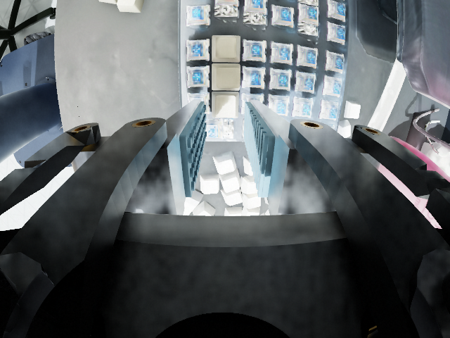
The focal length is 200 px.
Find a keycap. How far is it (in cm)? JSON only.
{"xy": [221, 160], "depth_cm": 17.5}
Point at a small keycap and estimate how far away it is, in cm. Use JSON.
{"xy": [223, 46], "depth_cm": 10.5}
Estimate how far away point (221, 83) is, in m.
0.12
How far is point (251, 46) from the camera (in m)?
0.11
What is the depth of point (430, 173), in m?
0.03
